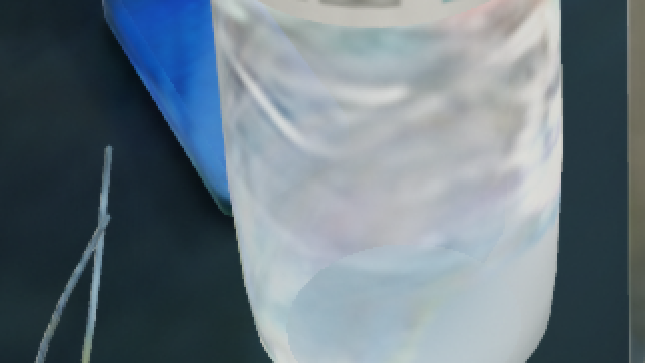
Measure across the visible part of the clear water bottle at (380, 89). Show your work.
Real size: about 6.4 cm
Endpoints: (220, 92), (560, 86)
Size in pixels = sqrt((560 - 220)^2 + (92 - 86)^2) = 340 px
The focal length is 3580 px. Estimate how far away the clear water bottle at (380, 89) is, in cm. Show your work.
Depth = focal length * real size / size in pixels = 3580 * 6.4 / 340 = 67.4 cm
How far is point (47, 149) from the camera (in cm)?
78.0
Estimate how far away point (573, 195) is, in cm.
76.6
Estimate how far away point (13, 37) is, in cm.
81.0
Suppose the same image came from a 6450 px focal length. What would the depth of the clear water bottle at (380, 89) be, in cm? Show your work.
Depth = focal length * real size / size in pixels = 6450 * 6.4 / 340 = 121.4 cm
